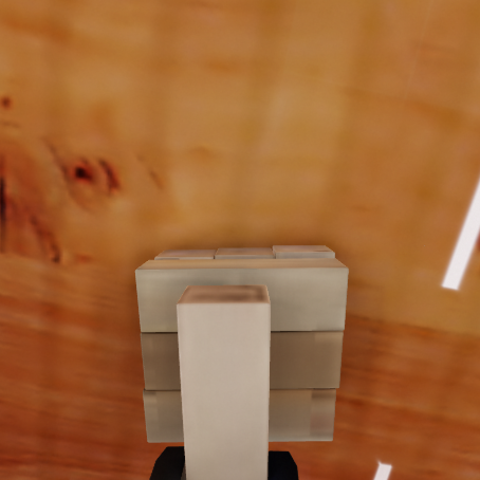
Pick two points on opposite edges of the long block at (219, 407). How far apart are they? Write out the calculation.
Actual size ≈ 2.4 cm
Endpoints: (182, 408), (268, 406)
Apparent size = √((268 − 182)² + (408 − 406)²) = 86 px
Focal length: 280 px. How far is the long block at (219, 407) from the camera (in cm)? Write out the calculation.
Depth = focal length × actual size / apparent size = 280 × 2.4 / 86 = 7.8 cm
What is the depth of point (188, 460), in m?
0.080
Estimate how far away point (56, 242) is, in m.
0.126
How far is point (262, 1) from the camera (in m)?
0.106
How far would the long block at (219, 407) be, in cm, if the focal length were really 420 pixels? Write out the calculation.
Depth = focal length × actual size / apparent size = 420 × 2.4 / 86 = 11.7 cm
